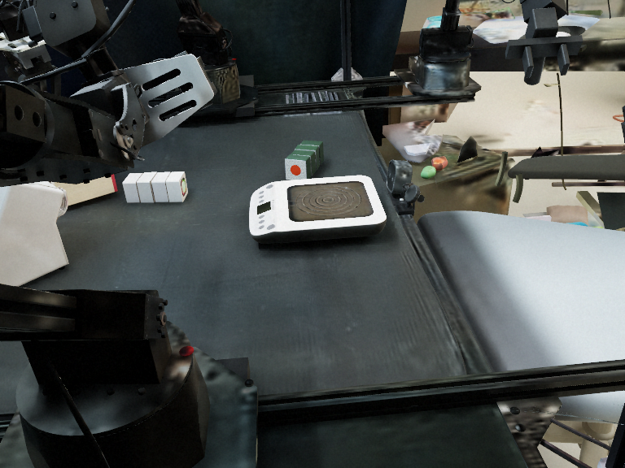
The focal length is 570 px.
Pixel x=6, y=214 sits 659 mm from the camera.
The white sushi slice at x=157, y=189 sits 880 mm from the camera.
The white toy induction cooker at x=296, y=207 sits 783 mm from the camera.
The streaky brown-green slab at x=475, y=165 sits 1394 mm from the camera.
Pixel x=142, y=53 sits 1373 mm from the camera.
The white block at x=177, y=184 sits 875 mm from the camera.
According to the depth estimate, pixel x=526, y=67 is 803 mm from the camera.
